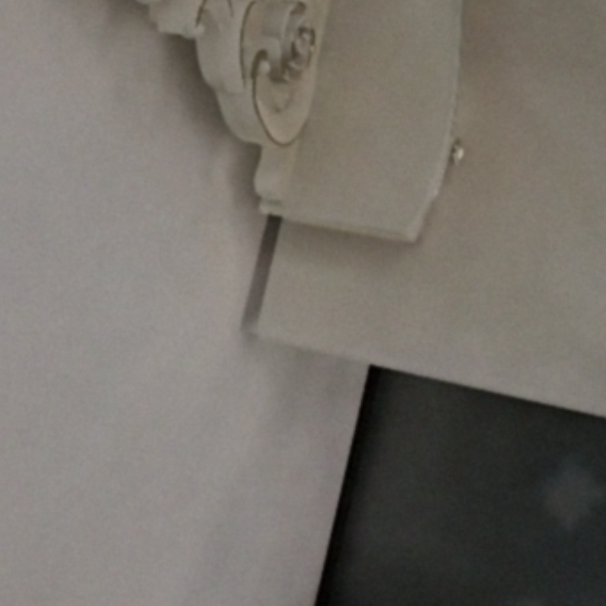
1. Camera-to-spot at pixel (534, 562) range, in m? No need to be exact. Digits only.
1.42
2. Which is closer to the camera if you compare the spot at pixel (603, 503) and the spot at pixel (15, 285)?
spot at pixel (15, 285)
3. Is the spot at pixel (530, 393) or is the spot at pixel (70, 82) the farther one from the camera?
spot at pixel (530, 393)
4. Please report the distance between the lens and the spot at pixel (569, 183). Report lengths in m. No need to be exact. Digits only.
0.74
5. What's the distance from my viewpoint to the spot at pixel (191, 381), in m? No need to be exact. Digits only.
0.75
